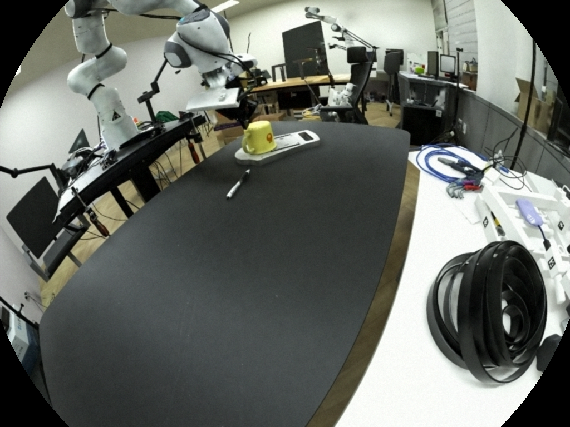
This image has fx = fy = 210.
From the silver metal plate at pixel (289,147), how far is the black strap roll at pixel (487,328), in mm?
Approx. 637 millimeters.
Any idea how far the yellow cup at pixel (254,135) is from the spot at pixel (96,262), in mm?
Approx. 606 millimeters.
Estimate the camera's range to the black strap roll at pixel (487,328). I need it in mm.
Approx. 126 millimeters.
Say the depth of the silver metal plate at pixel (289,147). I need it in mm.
Approx. 628 millimeters.
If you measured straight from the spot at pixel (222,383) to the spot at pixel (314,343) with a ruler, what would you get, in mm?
Approx. 131 millimeters.
